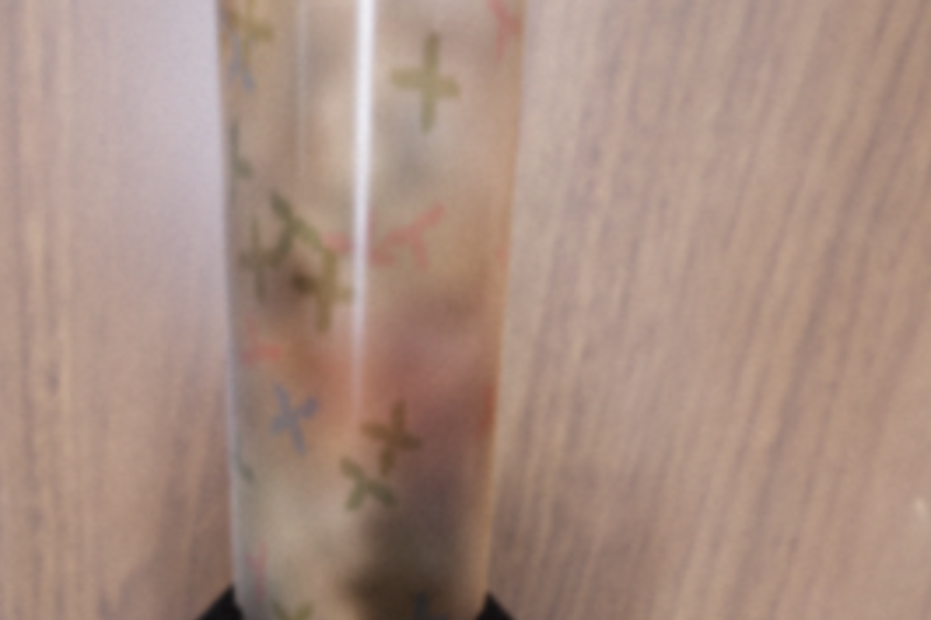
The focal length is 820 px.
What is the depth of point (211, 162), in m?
0.16
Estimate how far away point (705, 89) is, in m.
0.15
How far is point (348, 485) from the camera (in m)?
0.09
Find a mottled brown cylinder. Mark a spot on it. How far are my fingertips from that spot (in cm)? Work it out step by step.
Where the fingertips would meet: pixel (358, 617), depth ≈ 11.7 cm
Mottled brown cylinder: pixel (372, 618), depth ≈ 9.1 cm
Forward = object depth − fingertip depth = 9.1 − 11.7 = -2.6 cm
Right of the fingertips ≈ 0.1 cm
Down from the fingertips ≈ -0.6 cm
Distance = √(forward² + right² + down²) = √((-2.6)² + 0.1² + (-0.6)²) = 2.7 cm
